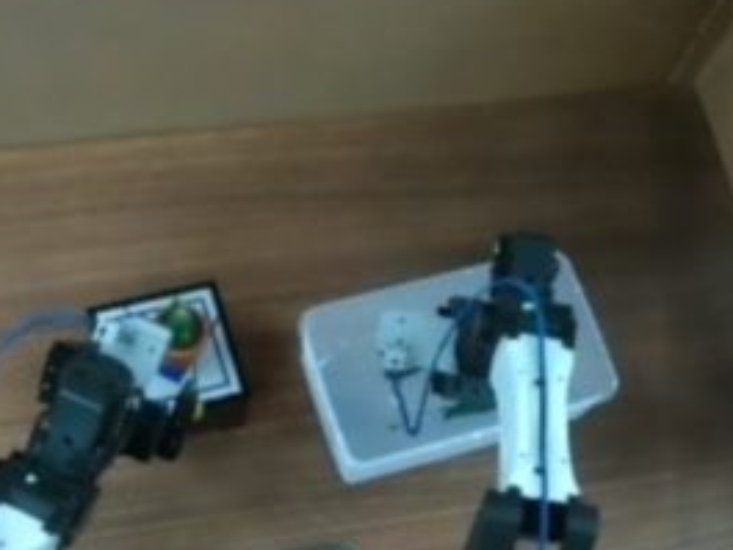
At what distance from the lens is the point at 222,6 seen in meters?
1.587

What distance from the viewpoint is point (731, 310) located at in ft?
5.935

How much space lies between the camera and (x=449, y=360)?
4.843 feet

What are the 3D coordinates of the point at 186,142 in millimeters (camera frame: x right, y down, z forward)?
(-209, -154, 1796)

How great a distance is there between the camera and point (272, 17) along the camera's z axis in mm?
1623

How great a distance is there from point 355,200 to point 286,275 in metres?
0.129

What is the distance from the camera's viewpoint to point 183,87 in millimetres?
1713

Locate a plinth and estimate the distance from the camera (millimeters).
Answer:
(236,407), 1594 millimeters

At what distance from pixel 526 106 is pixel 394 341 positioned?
0.524m

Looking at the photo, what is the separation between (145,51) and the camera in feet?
5.360

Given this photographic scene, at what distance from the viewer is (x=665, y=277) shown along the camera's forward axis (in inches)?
71.45

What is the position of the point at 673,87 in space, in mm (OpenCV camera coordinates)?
(389, -238, 1934)

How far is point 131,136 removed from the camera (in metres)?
1.787
